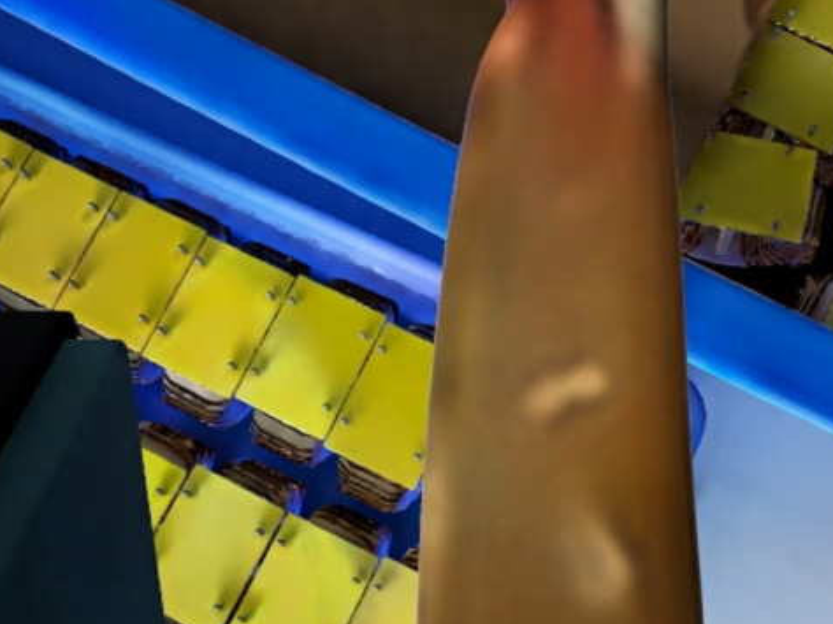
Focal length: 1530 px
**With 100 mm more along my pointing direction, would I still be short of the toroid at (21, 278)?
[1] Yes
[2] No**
[1] Yes

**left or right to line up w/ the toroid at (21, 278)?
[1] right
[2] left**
[2] left

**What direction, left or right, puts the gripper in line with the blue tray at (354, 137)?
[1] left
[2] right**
[1] left

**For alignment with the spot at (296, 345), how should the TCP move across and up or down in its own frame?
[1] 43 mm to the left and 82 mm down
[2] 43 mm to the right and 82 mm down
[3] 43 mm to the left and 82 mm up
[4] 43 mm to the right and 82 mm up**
[1] 43 mm to the left and 82 mm down

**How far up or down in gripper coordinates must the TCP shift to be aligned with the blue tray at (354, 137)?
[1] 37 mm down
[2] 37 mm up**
[1] 37 mm down

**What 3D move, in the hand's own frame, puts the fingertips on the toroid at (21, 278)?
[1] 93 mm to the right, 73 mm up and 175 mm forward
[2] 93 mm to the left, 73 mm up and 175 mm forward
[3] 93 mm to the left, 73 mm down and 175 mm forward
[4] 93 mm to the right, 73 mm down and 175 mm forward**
[3] 93 mm to the left, 73 mm down and 175 mm forward

